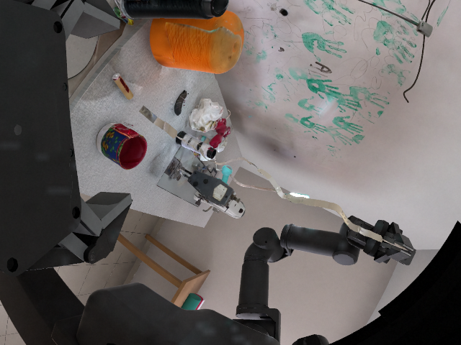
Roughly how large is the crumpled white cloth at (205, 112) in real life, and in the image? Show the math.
Real size: about 10.6 cm
Edges: (196, 130), (212, 102)
Size in the image = sqrt((212 - 196)^2 + (130 - 102)^2) = 32 px
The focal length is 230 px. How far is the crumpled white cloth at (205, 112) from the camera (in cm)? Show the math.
Depth = focal length * real size / size in the image = 230 * 10.6 / 32 = 76.2 cm
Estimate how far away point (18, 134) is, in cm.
4.3
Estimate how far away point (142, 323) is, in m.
0.281
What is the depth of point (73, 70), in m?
0.319
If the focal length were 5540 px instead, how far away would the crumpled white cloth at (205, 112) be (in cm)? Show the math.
Depth = focal length * real size / size in the image = 5540 * 10.6 / 32 = 1835.1 cm
